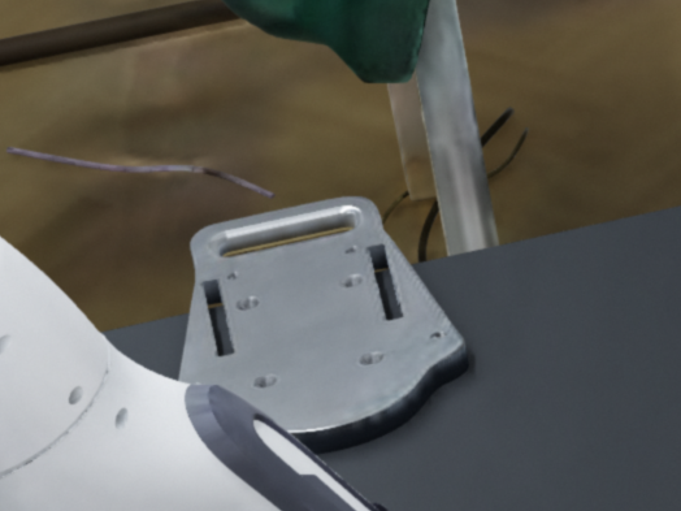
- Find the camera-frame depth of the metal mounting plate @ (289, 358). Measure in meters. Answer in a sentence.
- The image puts the metal mounting plate @ (289, 358) at a depth of 4.34 m.
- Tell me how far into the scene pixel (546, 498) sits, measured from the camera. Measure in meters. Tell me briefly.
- The camera sees pixel (546, 498) at a depth of 4.18 m.
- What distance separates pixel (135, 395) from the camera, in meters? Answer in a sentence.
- From the viewpoint of this photo, pixel (135, 395) is 3.46 m away.
